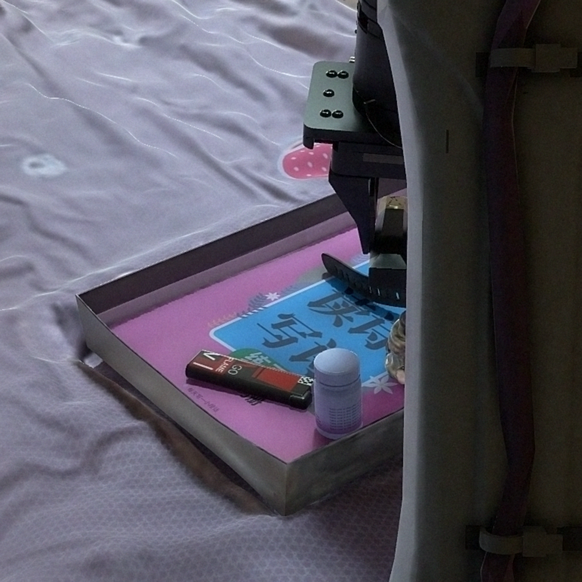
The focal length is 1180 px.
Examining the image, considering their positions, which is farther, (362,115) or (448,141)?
(362,115)

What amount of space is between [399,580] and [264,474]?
0.34 meters

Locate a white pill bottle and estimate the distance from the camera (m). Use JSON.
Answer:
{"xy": [341, 420], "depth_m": 0.656}

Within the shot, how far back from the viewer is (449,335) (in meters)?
0.26

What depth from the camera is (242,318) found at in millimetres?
778

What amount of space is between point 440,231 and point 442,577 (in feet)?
0.26

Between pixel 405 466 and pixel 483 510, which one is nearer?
pixel 483 510

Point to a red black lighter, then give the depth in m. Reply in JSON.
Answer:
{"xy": [253, 376], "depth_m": 0.705}

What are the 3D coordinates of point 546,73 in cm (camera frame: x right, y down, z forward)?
(5.4, -4.6, 25.0)

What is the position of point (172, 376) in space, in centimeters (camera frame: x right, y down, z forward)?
(-7.3, 5.3, 72.7)

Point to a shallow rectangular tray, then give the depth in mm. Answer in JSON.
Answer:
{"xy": [292, 228], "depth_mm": 850}

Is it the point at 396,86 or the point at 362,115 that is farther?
the point at 362,115

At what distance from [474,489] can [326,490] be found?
14.85 inches

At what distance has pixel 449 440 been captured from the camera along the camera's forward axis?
0.26 m

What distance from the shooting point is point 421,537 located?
267 mm

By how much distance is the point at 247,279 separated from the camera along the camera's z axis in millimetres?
821

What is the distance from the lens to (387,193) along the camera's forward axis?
35.36 inches

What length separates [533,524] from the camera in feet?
0.86

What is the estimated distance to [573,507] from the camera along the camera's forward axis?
0.859 feet

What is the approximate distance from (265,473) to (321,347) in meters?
0.14
